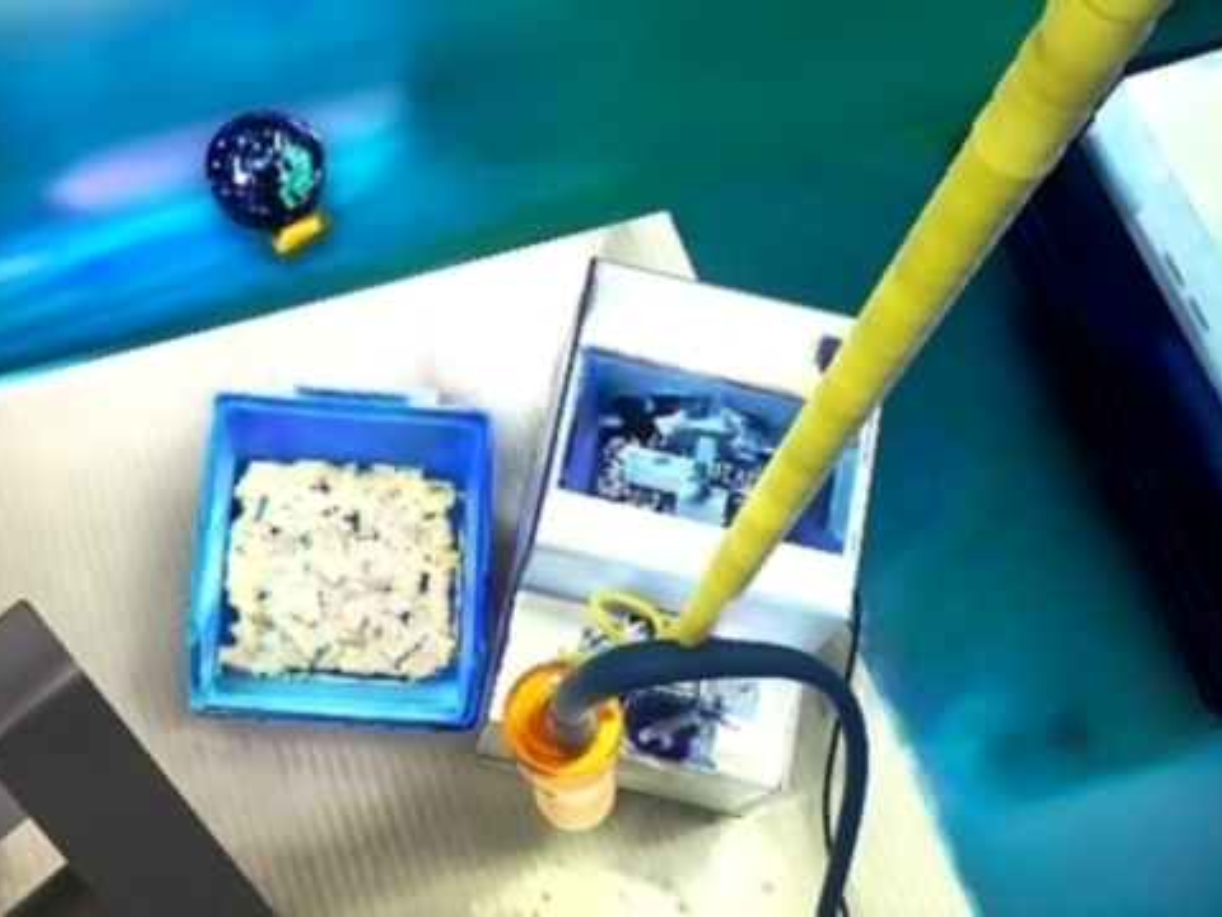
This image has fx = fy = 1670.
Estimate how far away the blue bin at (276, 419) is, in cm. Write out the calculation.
True span ≈ 14.0 cm
Edge pixels: (331, 725), (351, 385)
Span in the image = √((351 - 331)² + (725 - 385)²) = 341 px
Distance from the camera = focal length × true span / span in the image = 1670 × 14.0 / 341 = 68.6 cm
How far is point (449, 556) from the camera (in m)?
0.73
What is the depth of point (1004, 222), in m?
0.20
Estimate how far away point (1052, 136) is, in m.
0.18
